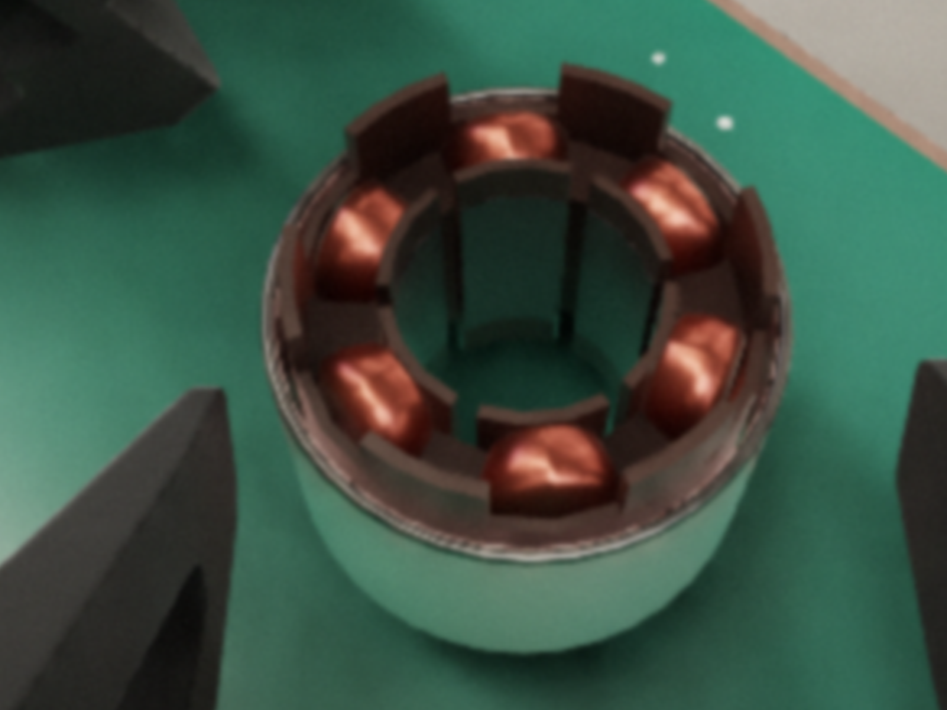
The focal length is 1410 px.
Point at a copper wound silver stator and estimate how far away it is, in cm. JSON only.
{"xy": [462, 225], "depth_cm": 12.9}
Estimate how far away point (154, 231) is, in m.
0.164
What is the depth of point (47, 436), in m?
0.150
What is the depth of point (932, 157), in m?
0.171
